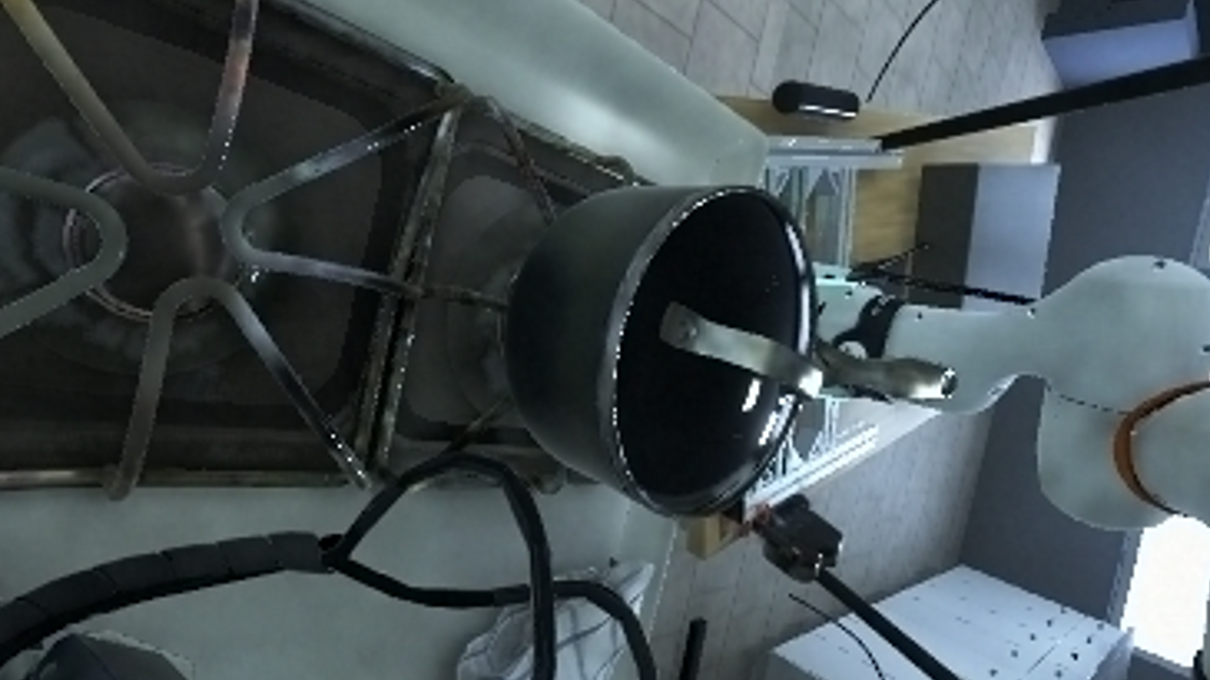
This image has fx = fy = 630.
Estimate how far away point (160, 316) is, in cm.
22.8
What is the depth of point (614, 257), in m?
0.270
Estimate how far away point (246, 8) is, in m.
0.232
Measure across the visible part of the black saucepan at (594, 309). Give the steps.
Real size ≈ 14.0 cm
Edges: (560, 460), (623, 185)
Size in pixels = √((623 - 560)² + (460 - 185)²) = 282 px
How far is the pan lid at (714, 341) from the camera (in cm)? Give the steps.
Real size ≈ 16.7 cm
Edges: (714, 185), (714, 514)
Size in pixels = 514 - 185 = 329 px
Distance = focal length × real size / size in pixels = 630 × 16.7 / 329 = 32.0 cm
